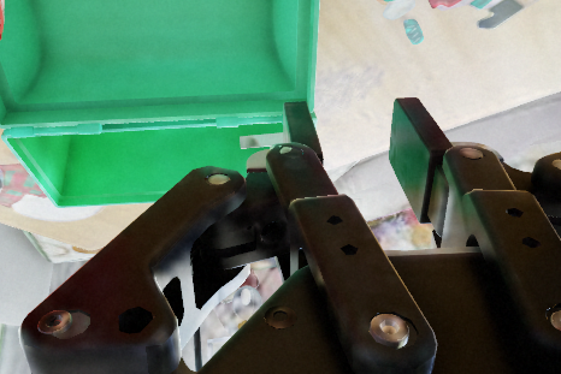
Sideways distance, fingertips to the surface at 495,67?
Answer: Right 11.0 cm
Is the surface at 142,106 left or right of the robot hand?
Answer: Left
Distance from the end of the fingers to the surface at 318,95, please.
Answer: 16.2 cm
How far ahead of your fingertips is the surface at 142,106, counting only the way the gripper faces?
Answer: 7.0 cm
